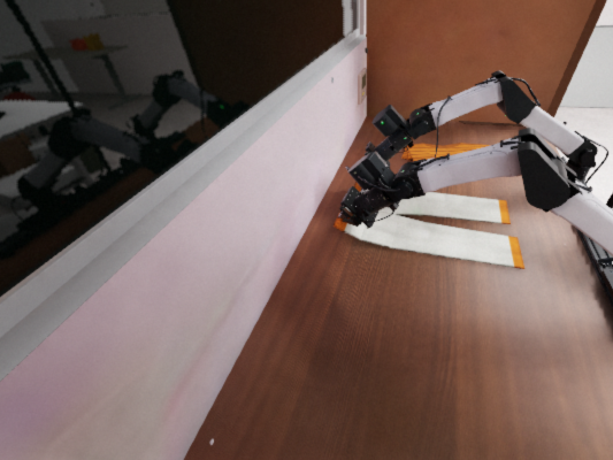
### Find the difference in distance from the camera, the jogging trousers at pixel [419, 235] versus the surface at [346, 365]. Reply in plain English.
Looks like 10.0 inches.

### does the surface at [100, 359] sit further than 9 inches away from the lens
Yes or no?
Yes

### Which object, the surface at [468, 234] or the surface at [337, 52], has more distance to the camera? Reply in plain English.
The surface at [337, 52].

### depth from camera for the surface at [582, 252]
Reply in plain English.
Its depth is about 29.8 inches.

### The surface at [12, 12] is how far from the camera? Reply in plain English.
It's roughly 11.5 inches from the lens.

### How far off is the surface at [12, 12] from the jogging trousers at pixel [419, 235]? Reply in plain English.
Approximately 33.1 inches.

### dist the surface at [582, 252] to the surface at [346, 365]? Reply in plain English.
My estimate is 26.7 inches.

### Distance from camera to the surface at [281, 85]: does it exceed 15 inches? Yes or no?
Yes

